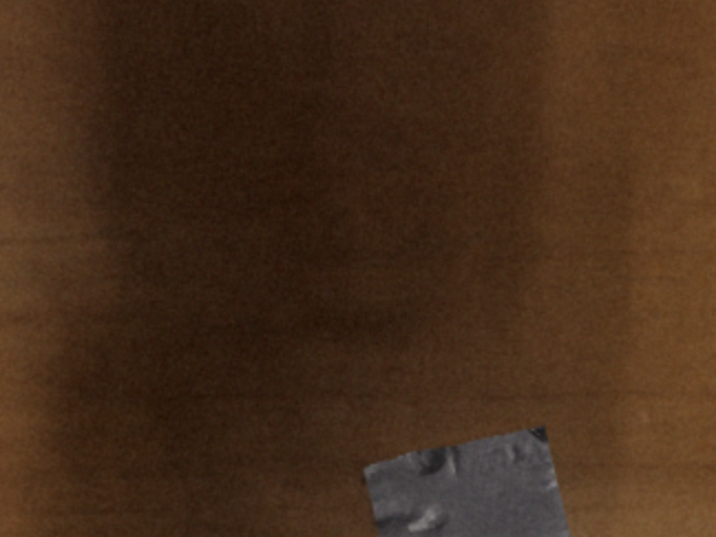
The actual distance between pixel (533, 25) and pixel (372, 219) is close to 0.062 m.
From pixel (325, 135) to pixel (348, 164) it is 0.009 m.
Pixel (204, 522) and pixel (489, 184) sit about 0.113 m from each other.
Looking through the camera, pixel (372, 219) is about 0.254 m away.
